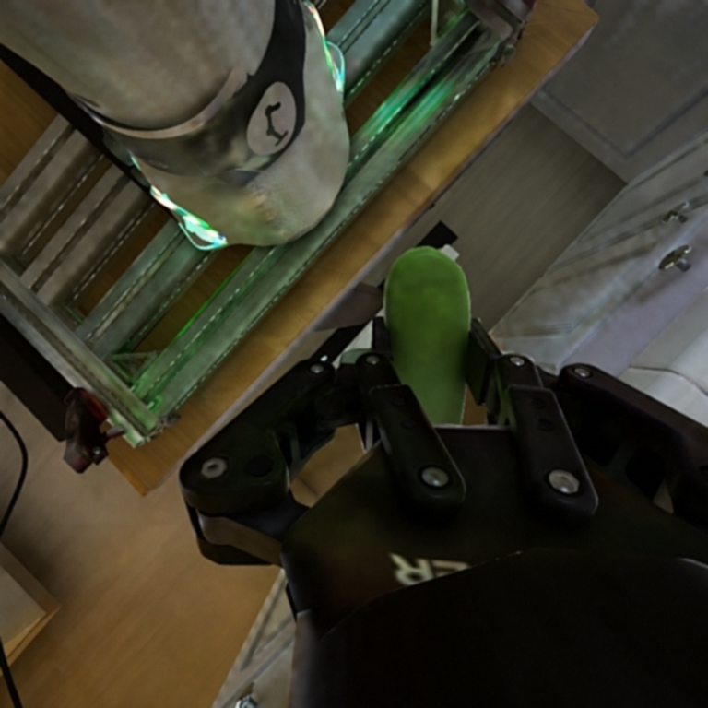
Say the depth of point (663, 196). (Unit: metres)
0.657 metres.
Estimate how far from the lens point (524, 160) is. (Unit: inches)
45.6 inches.
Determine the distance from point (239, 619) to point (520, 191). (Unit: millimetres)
1637 millimetres.
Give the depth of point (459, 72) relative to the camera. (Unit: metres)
0.312 metres.
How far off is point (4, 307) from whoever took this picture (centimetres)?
36.2 centimetres.
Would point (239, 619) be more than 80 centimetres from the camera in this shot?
Yep.
